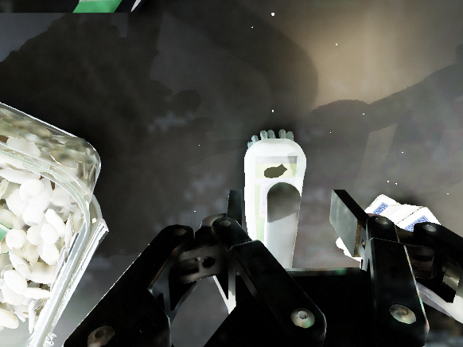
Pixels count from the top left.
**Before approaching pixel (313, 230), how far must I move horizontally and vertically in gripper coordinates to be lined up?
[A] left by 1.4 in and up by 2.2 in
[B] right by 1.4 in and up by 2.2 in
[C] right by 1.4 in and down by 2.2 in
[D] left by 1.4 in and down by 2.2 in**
[C]

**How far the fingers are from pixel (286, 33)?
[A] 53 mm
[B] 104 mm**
[B]

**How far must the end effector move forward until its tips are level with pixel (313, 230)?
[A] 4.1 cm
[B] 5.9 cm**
[B]

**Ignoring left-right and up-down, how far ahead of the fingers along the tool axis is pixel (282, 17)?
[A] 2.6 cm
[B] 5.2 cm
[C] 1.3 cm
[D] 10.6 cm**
[A]

